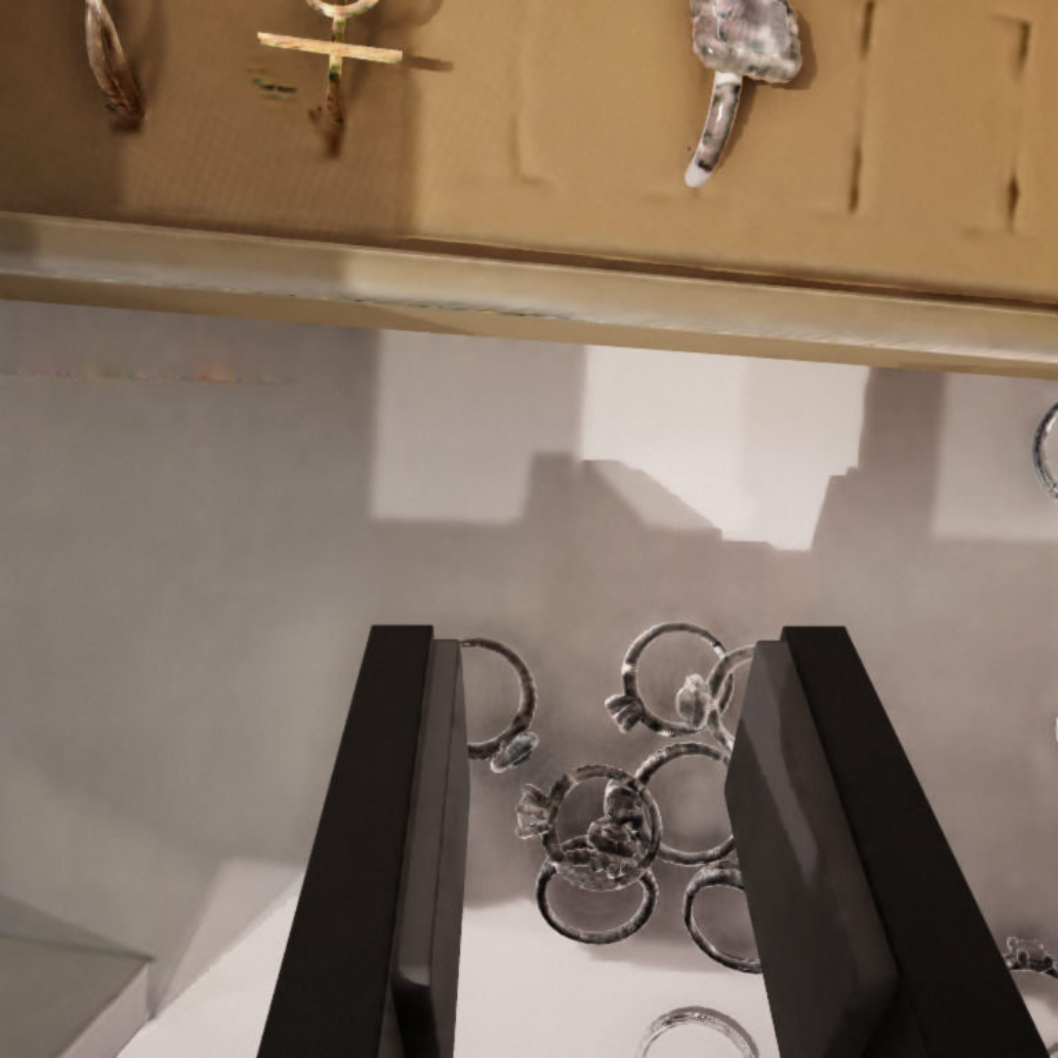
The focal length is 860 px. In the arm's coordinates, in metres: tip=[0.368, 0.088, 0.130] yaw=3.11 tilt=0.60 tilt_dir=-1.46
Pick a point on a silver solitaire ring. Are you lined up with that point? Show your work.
Silver solitaire ring: pixel (621, 710)
Spot straight below the gripper: (605, 640)
Offset right in the image ≈ 0.002 m
Offset up in the image ≈ -0.011 m
Image right, in the arm's axes = (cos(yaw), sin(yaw)) = (cos(3.11), sin(3.11)) = (-1.000, 0.032)
Image up, in the arm's axes = (-sin(yaw), cos(yaw)) = (-0.032, -1.000)
Move = offset right * image right + offset up * image up = 0.002 * (-1.000, 0.032) + (-0.011) * (-0.032, -1.000) = (-0.002, 0.011) m
Target = tip + move = (0.368, 0.088) + (-0.002, 0.011) = (0.366, 0.099) m
Length of the move = sqrt((-0.002)^2 + 0.011^2) = 0.011 m
Lined up (within 0.02 m)? 0.011 < 0.02, so yes
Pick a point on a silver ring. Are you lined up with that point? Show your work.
Silver ring: pixel (542, 813)
Spot straight below the gripper: (605, 640)
Offset right in the image ≈ -0.010 m
Offset up in the image ≈ -0.025 m
Image right, in the arm's axes = (cos(yaw), sin(yaw)) = (cos(3.11), sin(3.11)) = (-1.000, 0.032)
Image up, in the arm's axes = (-sin(yaw), cos(yaw)) = (-0.032, -1.000)
Move = offset right * image right + offset up * image up = -0.010 * (-1.000, 0.032) + (-0.025) * (-0.032, -1.000) = (0.011, 0.025) m
Target = tip + move = (0.368, 0.088) + (0.011, 0.025) = (0.379, 0.113) m
Length of the move = sqrt(0.011^2 + 0.025^2) = 0.027 m
Lined up (within 0.02 m)? 0.027 >= 0.02, so no
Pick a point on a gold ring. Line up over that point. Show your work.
Gold ring: pixel (358, 7)
Spot straight below the gripper: (605, 640)
Offset right in the image ≈ -0.023 m
Offset up in the image ≈ 0.072 m
Image right, in the arm's axes = (cos(yaw), sin(yaw)) = (cos(3.11), sin(3.11)) = (-1.000, 0.032)
Image up, in the arm's axes = (-sin(yaw), cos(yaw)) = (-0.032, -1.000)
Move = offset right * image right + offset up * image up = -0.023 * (-1.000, 0.032) + 0.072 * (-0.032, -1.000) = (0.021, -0.073) m
Target = tip + move = (0.368, 0.088) + (0.021, -0.073) = (0.389, 0.015) m
Length of the move = sqrt(0.021^2 + (-0.073)^2) = 0.076 m
Lined up before moving (within 0.02 m)? 0.076 >= 0.02, so no
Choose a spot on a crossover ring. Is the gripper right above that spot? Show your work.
Crossover ring: pixel (128, 97)
Spot straight below the gripper: (605, 640)
Offset right in the image ≈ -0.046 m
Offset up in the image ≈ 0.066 m
Image right, in the arm's axes = (cos(yaw), sin(yaw)) = (cos(3.11), sin(3.11)) = (-1.000, 0.032)
Image up, in the arm's axes = (-sin(yaw), cos(yaw)) = (-0.032, -1.000)
Move = offset right * image right + offset up * image up = -0.046 * (-1.000, 0.032) + 0.066 * (-0.032, -1.000) = (0.044, -0.067) m
Target = tip + move = (0.368, 0.088) + (0.044, -0.067) = (0.412, 0.021) m
Length of the move = sqrt(0.044^2 + (-0.067)^2) = 0.080 m
Lined up (within 0.02 m)? 0.080 >= 0.02, so no
